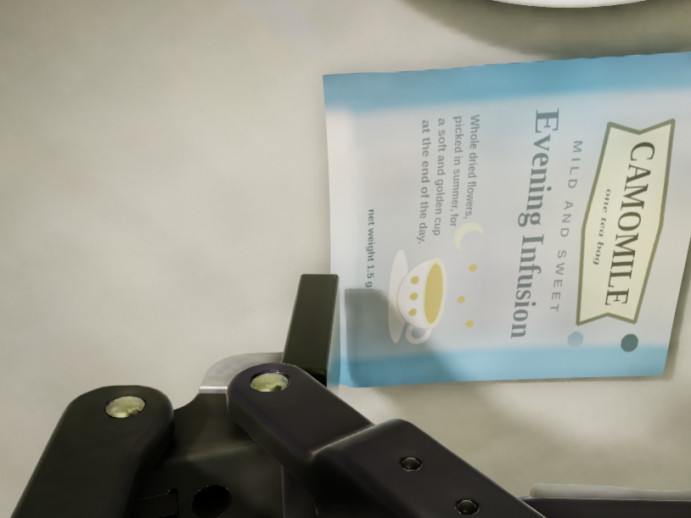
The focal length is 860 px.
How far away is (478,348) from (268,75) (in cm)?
7.3

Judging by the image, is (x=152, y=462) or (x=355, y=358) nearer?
(x=152, y=462)

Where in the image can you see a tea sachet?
(584, 158)

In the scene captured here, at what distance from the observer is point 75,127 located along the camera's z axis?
0.510ft

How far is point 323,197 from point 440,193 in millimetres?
22

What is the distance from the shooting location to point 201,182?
0.163 m

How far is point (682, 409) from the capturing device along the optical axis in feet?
0.675

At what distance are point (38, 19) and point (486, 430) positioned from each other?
130 millimetres

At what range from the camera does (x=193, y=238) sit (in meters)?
0.169

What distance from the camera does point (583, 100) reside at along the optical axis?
0.162m

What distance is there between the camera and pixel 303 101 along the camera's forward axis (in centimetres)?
15.8

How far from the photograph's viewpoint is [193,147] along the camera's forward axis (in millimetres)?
160

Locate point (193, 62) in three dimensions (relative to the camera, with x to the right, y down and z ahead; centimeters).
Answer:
(-2.7, -3.5, 15.2)

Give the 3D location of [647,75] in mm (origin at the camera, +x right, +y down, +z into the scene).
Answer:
(56, -34, 161)

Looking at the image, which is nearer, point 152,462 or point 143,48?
point 152,462

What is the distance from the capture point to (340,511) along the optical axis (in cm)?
9.6

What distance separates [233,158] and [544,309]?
71mm

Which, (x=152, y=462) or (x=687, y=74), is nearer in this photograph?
(x=152, y=462)
